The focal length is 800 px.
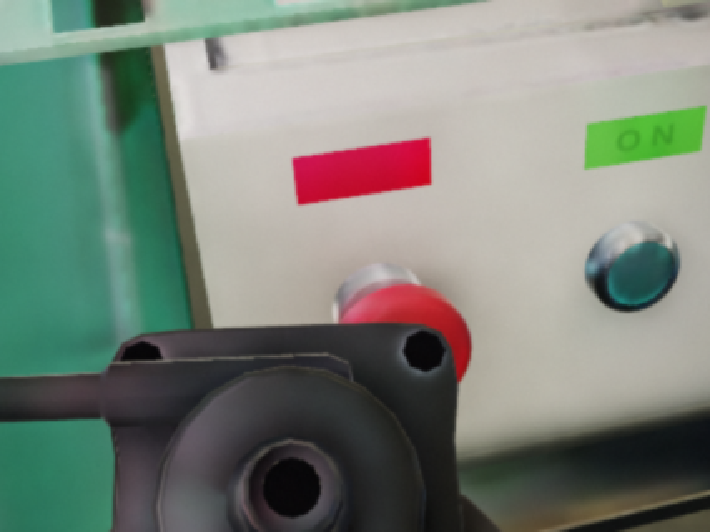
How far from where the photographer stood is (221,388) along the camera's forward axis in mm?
87

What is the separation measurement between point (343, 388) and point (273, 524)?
24 millimetres

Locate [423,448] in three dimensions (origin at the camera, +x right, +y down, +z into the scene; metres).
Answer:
(0.008, 0.022, 0.095)

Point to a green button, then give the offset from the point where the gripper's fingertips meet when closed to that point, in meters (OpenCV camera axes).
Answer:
[652,271], offset (0.102, -0.037, 0.136)

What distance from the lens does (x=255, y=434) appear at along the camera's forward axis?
85 mm

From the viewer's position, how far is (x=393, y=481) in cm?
8.5

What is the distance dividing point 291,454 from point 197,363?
0.087 feet

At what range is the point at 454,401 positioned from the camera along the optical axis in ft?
0.32

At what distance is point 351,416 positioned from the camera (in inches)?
3.42

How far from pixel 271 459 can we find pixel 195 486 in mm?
19

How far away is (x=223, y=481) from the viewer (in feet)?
0.27

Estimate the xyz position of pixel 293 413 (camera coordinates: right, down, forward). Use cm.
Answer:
(-0.7, 1.6, 8.6)

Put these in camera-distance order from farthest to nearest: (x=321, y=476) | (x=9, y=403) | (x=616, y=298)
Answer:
(x=616, y=298) → (x=9, y=403) → (x=321, y=476)

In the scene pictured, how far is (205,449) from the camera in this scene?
84mm

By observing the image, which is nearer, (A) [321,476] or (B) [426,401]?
(A) [321,476]

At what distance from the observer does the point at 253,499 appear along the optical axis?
66mm

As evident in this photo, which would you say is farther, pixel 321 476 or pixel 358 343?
pixel 358 343
